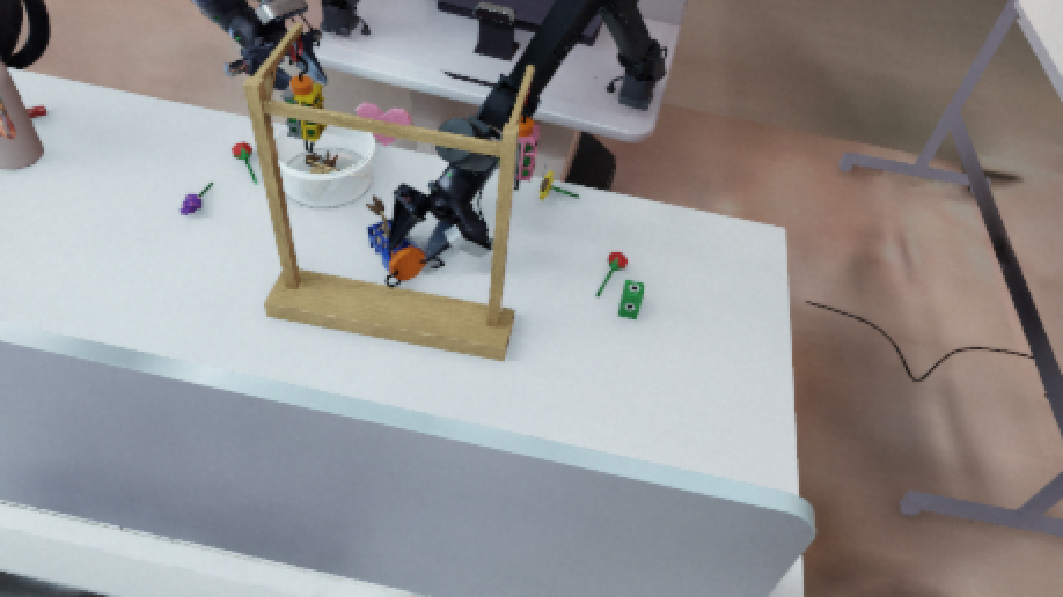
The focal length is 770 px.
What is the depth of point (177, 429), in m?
0.64
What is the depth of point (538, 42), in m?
1.08
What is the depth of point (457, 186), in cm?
108.2
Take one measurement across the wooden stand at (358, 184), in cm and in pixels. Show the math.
Actual span: about 29.9 cm
Edges: (259, 166), (511, 212)
Apparent span = sqrt((511 - 259)^2 + (212 - 166)^2) = 256 px
